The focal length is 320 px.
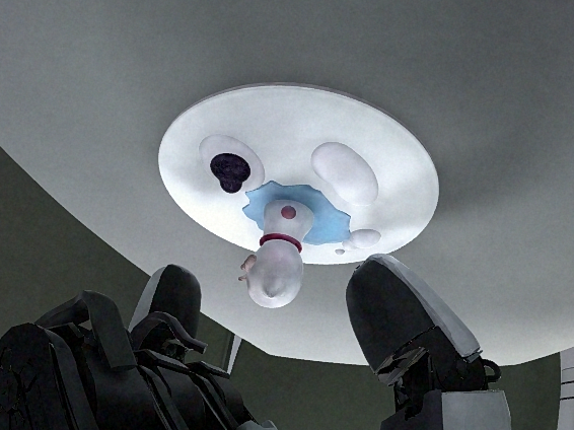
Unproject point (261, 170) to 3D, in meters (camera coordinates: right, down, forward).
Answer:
(-0.008, -0.014, 0.100)

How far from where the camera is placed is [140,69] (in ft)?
0.250

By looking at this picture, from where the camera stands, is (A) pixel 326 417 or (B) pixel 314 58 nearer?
(B) pixel 314 58

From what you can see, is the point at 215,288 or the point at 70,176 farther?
the point at 215,288

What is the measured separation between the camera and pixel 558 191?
8.7 cm

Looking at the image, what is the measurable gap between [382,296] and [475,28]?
2.97 inches

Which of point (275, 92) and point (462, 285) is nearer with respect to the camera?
point (275, 92)

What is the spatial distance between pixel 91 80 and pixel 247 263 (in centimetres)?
7.8

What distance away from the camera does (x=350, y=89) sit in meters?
0.075

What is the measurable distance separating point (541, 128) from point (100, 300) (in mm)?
108

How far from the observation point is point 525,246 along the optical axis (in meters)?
0.123

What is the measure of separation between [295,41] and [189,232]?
0.123 meters

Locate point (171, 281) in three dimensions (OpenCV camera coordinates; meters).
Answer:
(-0.038, 0.022, 0.098)

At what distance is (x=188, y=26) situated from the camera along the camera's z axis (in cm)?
6.4

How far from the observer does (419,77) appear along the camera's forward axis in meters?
0.067

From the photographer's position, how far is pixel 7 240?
0.861 ft

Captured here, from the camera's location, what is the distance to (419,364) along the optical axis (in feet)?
0.253
